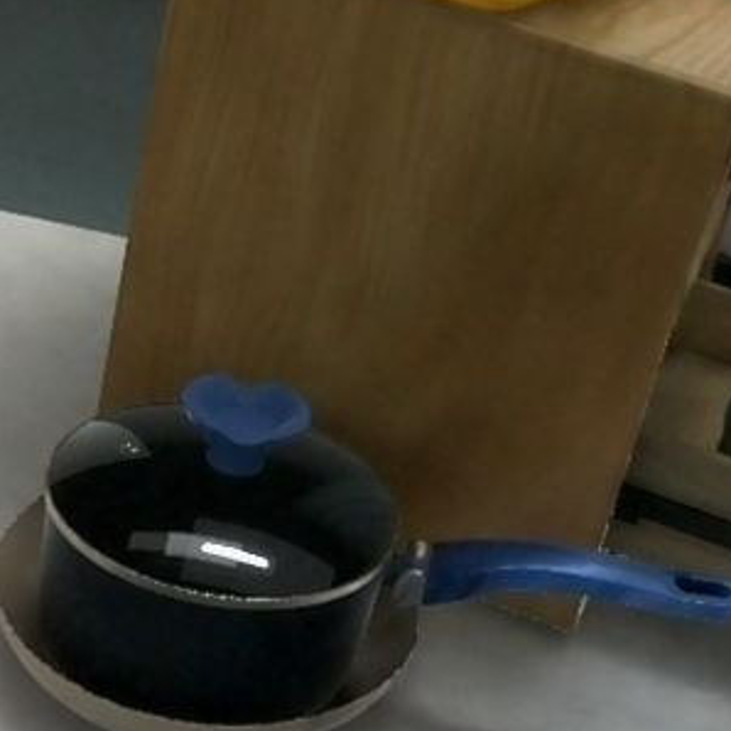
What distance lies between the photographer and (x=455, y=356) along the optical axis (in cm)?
79.3

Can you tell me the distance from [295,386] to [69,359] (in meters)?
0.23

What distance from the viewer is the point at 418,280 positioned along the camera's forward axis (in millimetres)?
784

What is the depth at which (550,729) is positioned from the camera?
760mm

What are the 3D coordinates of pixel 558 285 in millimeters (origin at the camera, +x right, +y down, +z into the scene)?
(103, -42, 758)

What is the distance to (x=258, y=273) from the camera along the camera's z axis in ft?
2.67

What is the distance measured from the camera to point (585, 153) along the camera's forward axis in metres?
0.73

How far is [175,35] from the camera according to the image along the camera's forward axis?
0.78 meters

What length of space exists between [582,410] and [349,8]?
0.25m

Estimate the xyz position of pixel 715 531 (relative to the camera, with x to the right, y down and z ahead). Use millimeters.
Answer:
(198, 94, 807)

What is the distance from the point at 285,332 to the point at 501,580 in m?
0.20

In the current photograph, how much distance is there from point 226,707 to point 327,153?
0.29 meters

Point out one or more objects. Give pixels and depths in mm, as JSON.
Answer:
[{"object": "glass lid", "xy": [160, 511], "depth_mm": 674}, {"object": "black pot", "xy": [111, 621], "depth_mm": 669}]

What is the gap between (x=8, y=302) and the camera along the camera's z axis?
3.441ft

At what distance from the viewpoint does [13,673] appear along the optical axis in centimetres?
72.0
